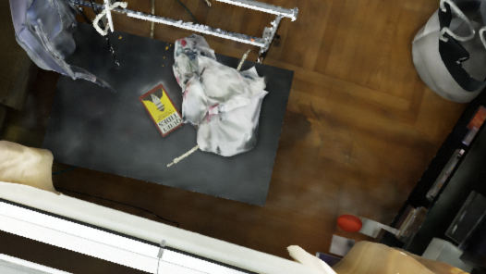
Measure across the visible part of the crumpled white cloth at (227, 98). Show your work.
Real size ≈ 32.2 cm
Edge pixels: (181, 87), (260, 107)
Size in the image = √((260 − 181)² + (107 − 87)²) = 81 px
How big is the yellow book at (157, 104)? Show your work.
Real size ≈ 18.3 cm
Edge pixels: (149, 90), (174, 130)
Size in the image = √((174 − 149)² + (130 − 90)²) = 47 px
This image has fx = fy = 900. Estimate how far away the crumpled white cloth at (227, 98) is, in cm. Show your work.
Depth = focal length × real size ÷ size in the image = 900 × 32.2 ÷ 81 = 357.8 cm
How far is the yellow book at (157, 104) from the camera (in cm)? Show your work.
Depth = focal length × real size ÷ size in the image = 900 × 18.3 ÷ 47 = 350.4 cm
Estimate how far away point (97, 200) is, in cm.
396.7
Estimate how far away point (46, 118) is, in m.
3.97
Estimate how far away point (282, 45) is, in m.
4.09
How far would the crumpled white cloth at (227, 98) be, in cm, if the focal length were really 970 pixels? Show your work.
Depth = focal length × real size ÷ size in the image = 970 × 32.2 ÷ 81 = 385.6 cm
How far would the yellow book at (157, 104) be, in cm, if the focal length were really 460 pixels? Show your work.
Depth = focal length × real size ÷ size in the image = 460 × 18.3 ÷ 47 = 179.1 cm
